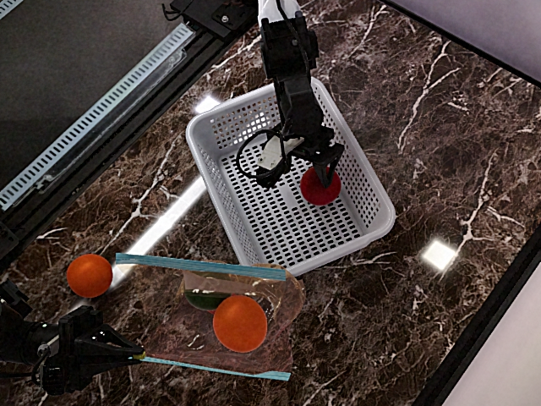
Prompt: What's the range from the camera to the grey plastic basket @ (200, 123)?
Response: approximately 1.171 m

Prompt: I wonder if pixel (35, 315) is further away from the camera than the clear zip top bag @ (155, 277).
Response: yes

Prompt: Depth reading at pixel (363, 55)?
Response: approximately 1.338 m

